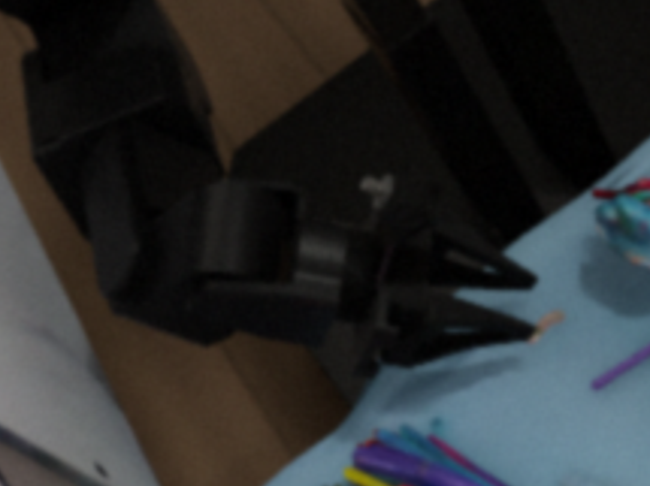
Pixel [294, 176] lies at roughly 1.71 m from the camera.
The camera is separated from pixel [207, 418] by 1.90 m.
Pixel [539, 40] has a depth from the camera of 1.36 m.
The camera is separated from pixel [288, 122] by 1.76 m.
In this photo, of pixel [222, 282] and pixel [273, 83], the one closer to the camera is pixel [222, 282].
Pixel [524, 89] appears at a camera distance of 1.41 m.
The 3D distance between pixel [222, 282] and pixel [294, 176] comes to 0.88 m.
